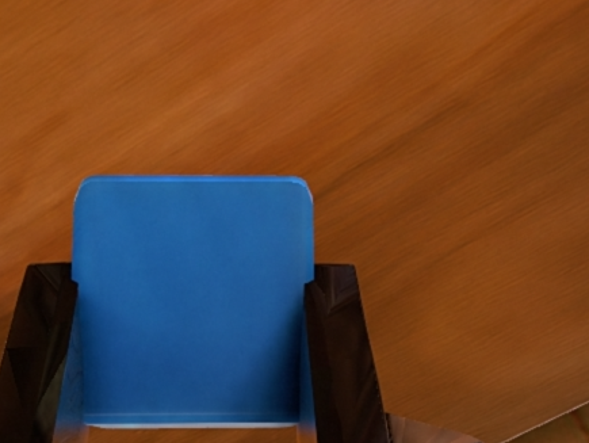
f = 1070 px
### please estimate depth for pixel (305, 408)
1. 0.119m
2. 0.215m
1. 0.119m

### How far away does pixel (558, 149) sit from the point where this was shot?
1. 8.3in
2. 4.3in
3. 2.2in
1. 8.3in

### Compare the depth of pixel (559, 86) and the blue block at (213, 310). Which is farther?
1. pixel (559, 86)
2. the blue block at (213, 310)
1. pixel (559, 86)

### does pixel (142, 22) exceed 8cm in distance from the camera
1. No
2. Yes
2. Yes

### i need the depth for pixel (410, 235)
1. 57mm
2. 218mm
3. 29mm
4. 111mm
2. 218mm

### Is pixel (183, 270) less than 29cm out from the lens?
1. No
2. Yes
2. Yes

